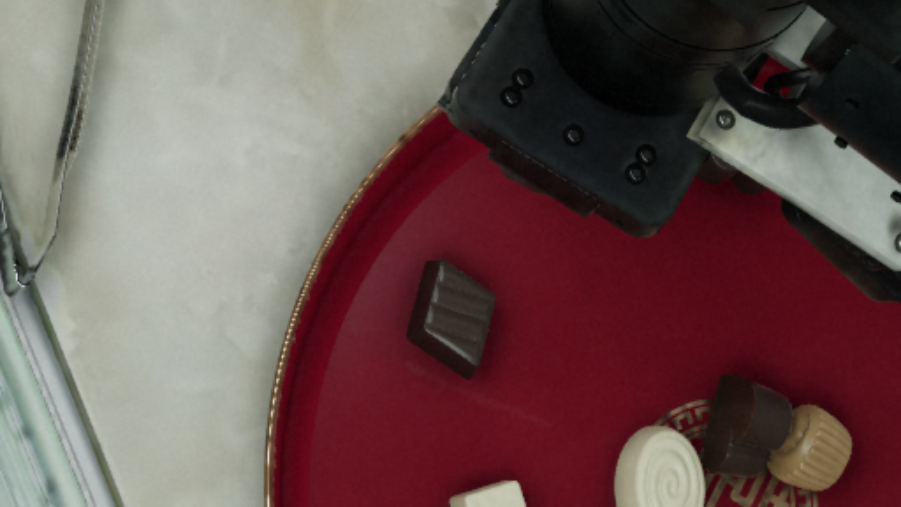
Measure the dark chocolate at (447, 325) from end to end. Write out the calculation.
Actual size ~ 2.8 cm
Opposite edges: (439, 360), (462, 273)
Size in pixels = sqrt((462 - 439)**2 + (360 - 273)**2) = 90 px
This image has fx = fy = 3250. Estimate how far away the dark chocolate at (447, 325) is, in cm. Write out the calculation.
Distance from the camera = focal length * actual size / size in pixels = 3250 * 2.8 / 90 = 101.1 cm
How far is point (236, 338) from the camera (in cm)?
97.9
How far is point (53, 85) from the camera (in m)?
0.982
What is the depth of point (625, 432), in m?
1.001
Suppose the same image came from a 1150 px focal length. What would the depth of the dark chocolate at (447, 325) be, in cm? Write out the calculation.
Distance from the camera = focal length * actual size / size in pixels = 1150 * 2.8 / 90 = 35.8 cm
